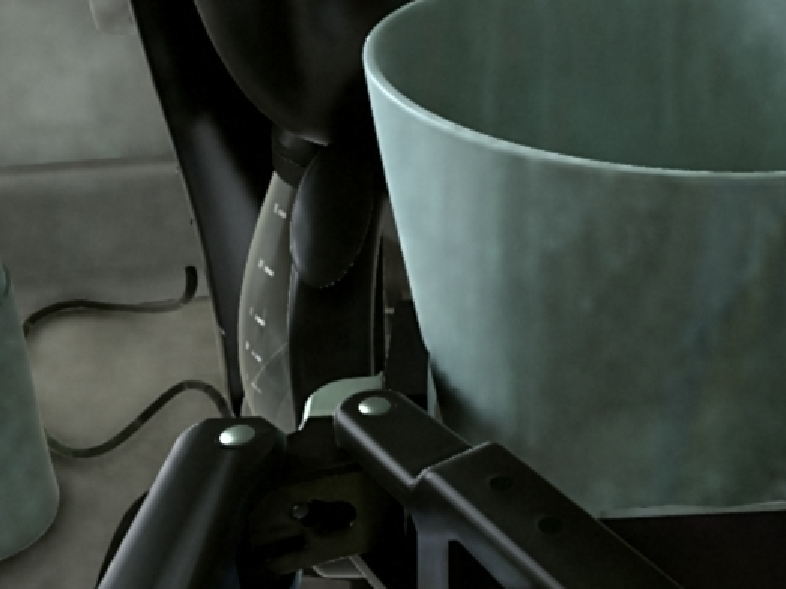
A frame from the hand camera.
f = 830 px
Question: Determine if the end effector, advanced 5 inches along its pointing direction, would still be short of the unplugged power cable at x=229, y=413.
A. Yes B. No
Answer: A

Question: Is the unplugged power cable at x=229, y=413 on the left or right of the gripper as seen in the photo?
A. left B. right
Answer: A

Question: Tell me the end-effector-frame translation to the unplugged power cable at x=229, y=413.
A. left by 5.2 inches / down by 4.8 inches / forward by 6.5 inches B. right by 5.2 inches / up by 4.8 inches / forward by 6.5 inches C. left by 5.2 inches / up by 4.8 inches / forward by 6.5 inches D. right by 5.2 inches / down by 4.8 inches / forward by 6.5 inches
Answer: A

